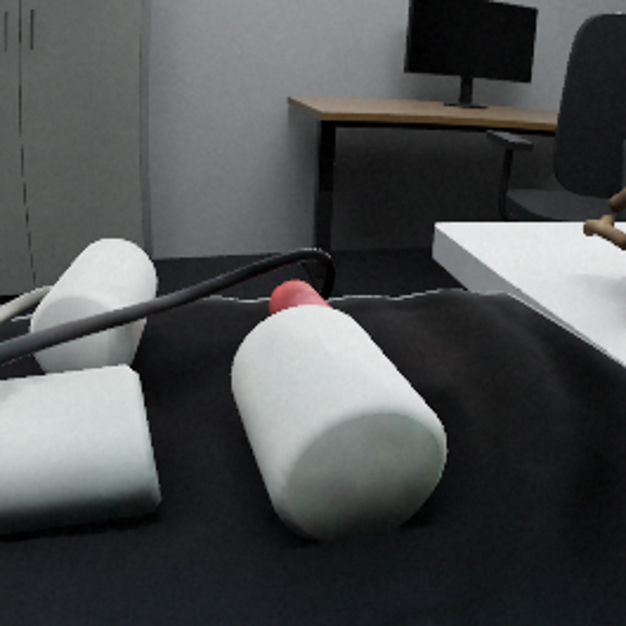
1. how far away is the spot at (494, 438) from the camera in this shot
Use cm. Format: JSON
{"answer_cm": 18.1}
2. Find the depth of the spot at (563, 168). Use cm. Format: JSON
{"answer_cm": 162.0}
3. Check whether the distance from the camera to the spot at (346, 504) exceeds 30 centimeters. Format: JSON
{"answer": false}
